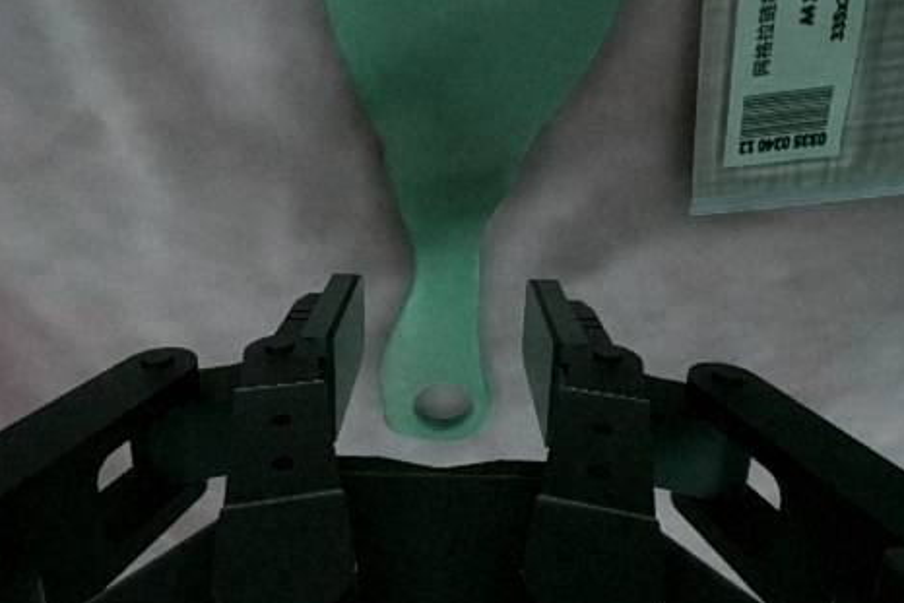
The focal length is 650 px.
- From where the fingers are now, what move reaches the point at (774, 202)? Give all three directions. Answer in a sentence.
- Measured from the fingertips in the gripper frame, the point at (774, 202) lies 7.7 centimetres to the right, 2.7 centimetres up and 0.7 centimetres forward.
- Is my end effector aligned on the point at (460, 169) inside 1.6 centimetres? Reply YES or NO.
- NO.
- Would moving the gripper 6.6 centimetres in its pointing direction leave it still before the point at (387, 355)? Reply YES or NO.
- NO.
- Would you say the end effector should go up or down, in its camera view, to point directly at the point at (387, 355)? Answer in a sentence.
- In my own camera frame, to point at the point at (387, 355) I have to go down.
- Distance from the jaw tips to the point at (460, 169) along the approach axis? Answer in a sentence.
- The along-axis distance from the fingertips to the point at (460, 169) works out to 0.8 centimetres.
- Would you say the point at (387, 355) is left or right of the gripper? Answer in a sentence.
- To line up with the point at (387, 355), the gripper must shift left.
